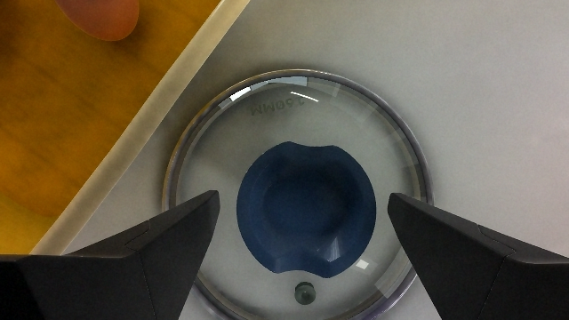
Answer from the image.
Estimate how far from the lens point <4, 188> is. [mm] 146
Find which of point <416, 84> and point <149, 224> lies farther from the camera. point <416, 84>
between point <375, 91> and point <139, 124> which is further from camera point <375, 91>
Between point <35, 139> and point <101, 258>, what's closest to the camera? point <101, 258>
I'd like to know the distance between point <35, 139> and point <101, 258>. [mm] 165
